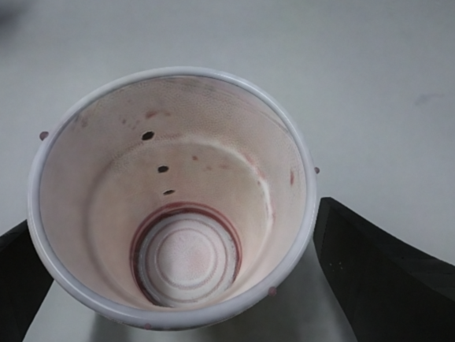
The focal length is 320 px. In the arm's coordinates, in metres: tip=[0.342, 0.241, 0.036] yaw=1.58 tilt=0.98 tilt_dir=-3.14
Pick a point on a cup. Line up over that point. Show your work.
Cup: pixel (190, 188)
Where the gripper would land: (192, 248)
Error right in the image ~ -0.001 m
Error up in the image ~ 0.022 m
Image right, in the arm's axes = (cos(yaw), sin(yaw)) = (cos(1.58), sin(1.58)) = (-0.009, 1.000)
Image up, in the arm's axes = (-sin(yaw), cos(yaw)) = (-1.000, -0.009)
Move = error right * image right + error up * image up = -0.001 * (-0.009, 1.000) + 0.022 * (-1.000, -0.009) = (-0.022, -0.001) m
New position = tip + move = (0.342, 0.241) + (-0.022, -0.001) = (0.320, 0.240) m
Length of the move = sqrt((-0.022)**2 + (-0.001)**2) = 0.022 m
Already lined up (within 0.02 m)? 0.022 >= 0.02, so no
